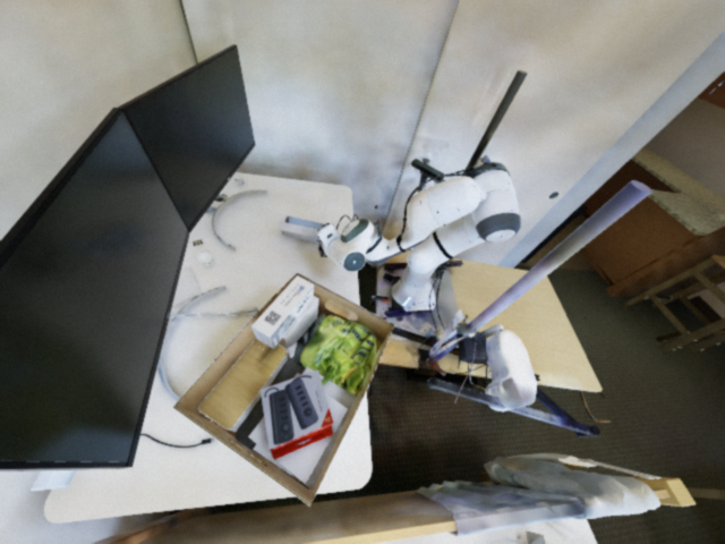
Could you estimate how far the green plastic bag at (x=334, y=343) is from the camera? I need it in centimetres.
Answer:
70.4 cm
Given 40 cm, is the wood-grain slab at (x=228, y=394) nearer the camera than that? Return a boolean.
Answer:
false
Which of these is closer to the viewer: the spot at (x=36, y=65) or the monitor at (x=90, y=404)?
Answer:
the monitor at (x=90, y=404)
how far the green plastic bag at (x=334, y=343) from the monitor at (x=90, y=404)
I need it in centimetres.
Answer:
46.7 cm
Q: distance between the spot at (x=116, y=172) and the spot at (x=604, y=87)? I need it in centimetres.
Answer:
202.8 cm
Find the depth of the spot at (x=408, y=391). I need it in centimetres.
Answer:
172.2 cm
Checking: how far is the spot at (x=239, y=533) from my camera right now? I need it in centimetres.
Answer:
67.6 cm
